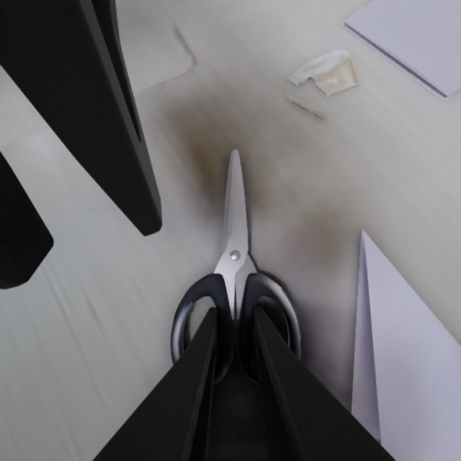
Relative to the gripper, the paper scrap at (312, 67) is on the right.
Only counting the approach direction, the paper scrap at (312, 67) is forward of the fingertip plane by 0.115 m.
The distance between the lens and the black handled scissors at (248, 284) is 0.107 m.
